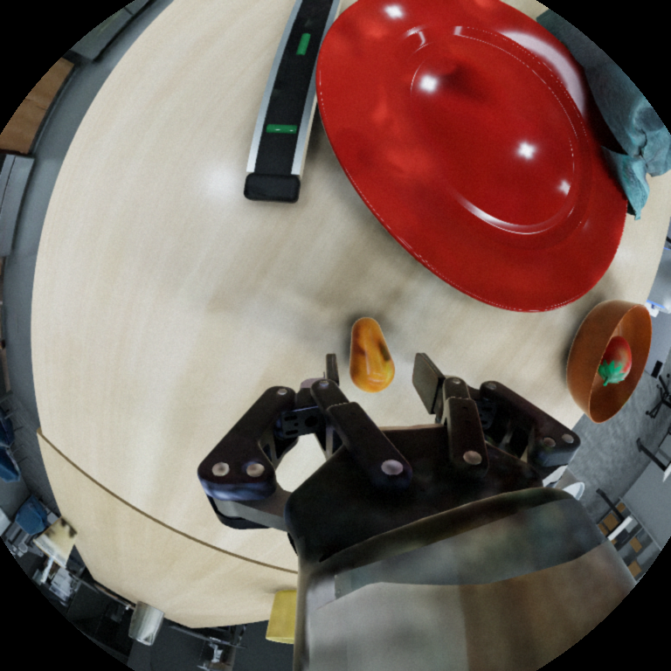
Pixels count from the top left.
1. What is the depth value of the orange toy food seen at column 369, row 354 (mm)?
154mm.
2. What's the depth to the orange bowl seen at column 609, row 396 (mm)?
178mm.
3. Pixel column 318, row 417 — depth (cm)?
11.4cm.
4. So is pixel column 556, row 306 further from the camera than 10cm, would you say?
Yes.
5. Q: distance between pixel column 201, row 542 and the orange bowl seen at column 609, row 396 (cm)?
54.9cm.
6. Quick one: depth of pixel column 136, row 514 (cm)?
25.4cm.
